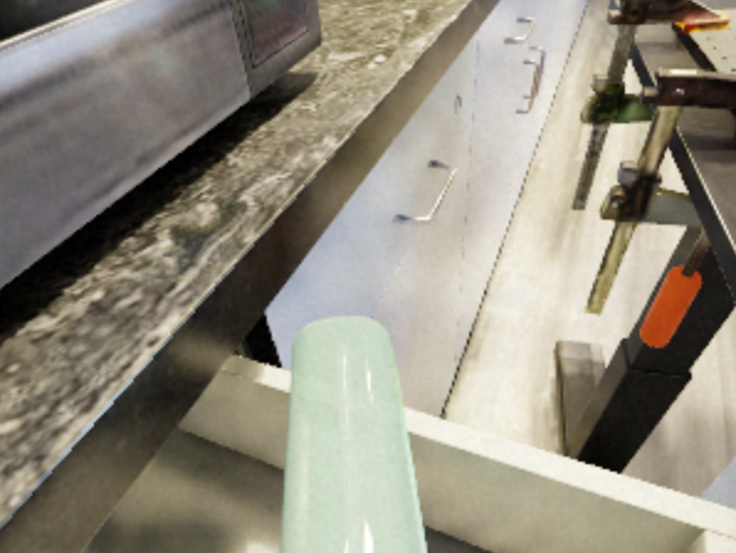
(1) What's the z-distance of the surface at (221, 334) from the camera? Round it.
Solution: 21 cm
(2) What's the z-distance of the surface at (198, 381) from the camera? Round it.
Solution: 20 cm
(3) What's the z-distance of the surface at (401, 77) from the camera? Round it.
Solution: 35 cm
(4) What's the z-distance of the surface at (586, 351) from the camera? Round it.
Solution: 105 cm
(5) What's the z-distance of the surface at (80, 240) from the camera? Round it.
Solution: 23 cm
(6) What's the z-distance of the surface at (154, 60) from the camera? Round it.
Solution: 22 cm
